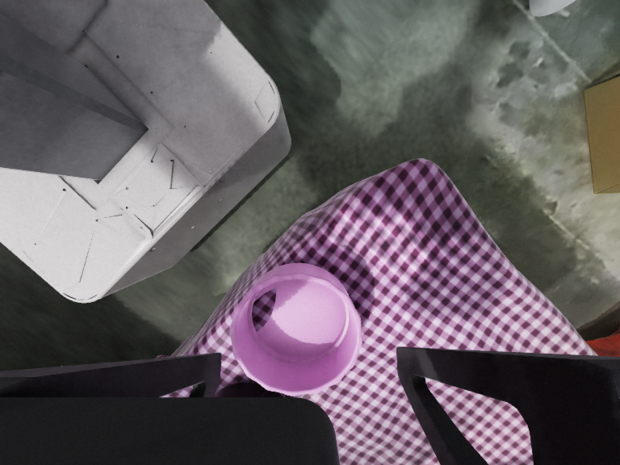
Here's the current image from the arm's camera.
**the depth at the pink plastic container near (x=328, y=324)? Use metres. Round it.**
0.12

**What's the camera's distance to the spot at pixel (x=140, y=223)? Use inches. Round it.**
13

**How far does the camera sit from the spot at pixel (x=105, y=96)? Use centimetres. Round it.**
26

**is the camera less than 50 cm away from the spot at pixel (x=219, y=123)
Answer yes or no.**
yes

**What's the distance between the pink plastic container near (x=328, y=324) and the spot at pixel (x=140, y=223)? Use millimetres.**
353

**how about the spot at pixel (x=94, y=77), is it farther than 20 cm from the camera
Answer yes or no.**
yes

